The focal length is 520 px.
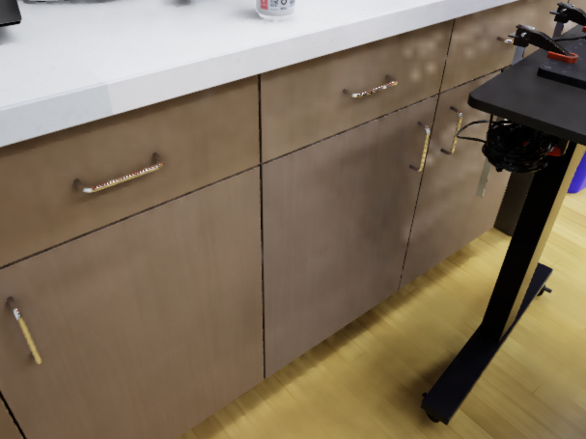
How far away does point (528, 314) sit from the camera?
57.21 inches

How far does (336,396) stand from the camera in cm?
123.5

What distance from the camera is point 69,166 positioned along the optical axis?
598 mm

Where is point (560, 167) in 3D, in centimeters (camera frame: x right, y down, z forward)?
(49.6, -9.7, 95.7)

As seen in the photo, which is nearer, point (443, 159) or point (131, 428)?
point (131, 428)

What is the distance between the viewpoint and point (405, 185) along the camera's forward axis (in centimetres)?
111.4

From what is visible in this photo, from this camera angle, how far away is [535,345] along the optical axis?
4.479ft

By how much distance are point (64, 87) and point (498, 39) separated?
86.7cm

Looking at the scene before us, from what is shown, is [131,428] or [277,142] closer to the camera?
[277,142]

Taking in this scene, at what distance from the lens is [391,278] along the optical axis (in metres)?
1.296

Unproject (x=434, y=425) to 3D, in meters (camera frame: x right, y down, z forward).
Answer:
(0.323, 0.468, 1.181)

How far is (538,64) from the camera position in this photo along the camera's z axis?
2.811 feet

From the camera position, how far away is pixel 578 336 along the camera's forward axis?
4.574 ft

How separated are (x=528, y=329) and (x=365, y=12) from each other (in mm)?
1032

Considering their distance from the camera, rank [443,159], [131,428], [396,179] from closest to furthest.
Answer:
[131,428]
[396,179]
[443,159]

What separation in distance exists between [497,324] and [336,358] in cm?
40.0

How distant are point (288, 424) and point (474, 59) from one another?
88.2 cm
